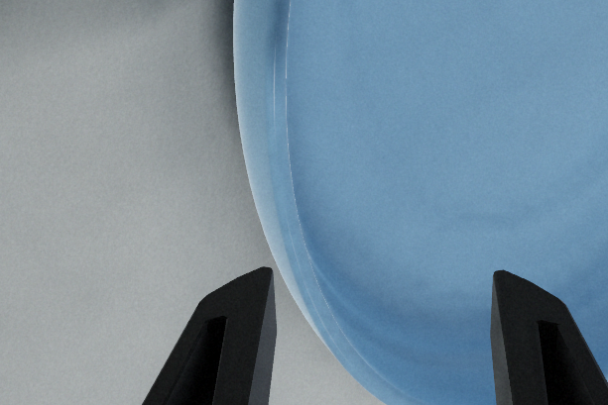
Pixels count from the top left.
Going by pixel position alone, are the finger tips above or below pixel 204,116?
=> The finger tips appear below pixel 204,116 in the photo.
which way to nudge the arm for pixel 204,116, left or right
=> To line up with pixel 204,116, the gripper must shift left.
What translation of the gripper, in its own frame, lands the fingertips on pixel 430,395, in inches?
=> Along the gripper's own axes, pixel 430,395 is offset from the fingertips by 0.3 in right, 2.4 in down and 2.0 in forward.
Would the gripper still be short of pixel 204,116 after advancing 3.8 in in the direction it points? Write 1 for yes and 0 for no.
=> 0
